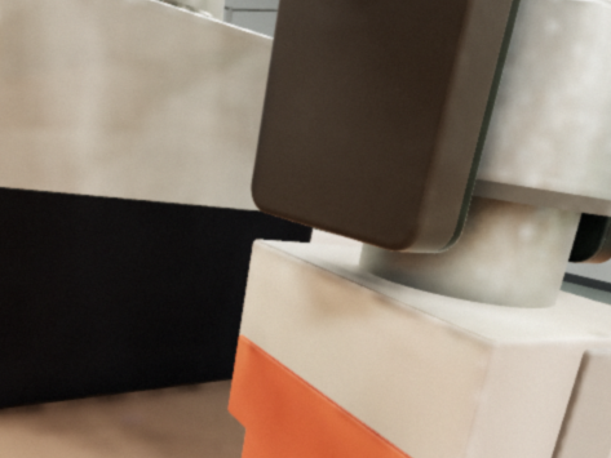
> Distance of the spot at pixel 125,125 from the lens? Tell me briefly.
Roughly 96 millimeters from the viewpoint.
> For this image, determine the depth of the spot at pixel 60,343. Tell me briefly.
Approximately 95 millimeters.
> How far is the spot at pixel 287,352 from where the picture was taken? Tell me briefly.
Maybe 67 millimeters.
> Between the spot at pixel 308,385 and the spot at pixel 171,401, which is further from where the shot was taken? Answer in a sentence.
The spot at pixel 171,401 lies farther out.
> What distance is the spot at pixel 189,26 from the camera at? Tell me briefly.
100 millimeters or so.
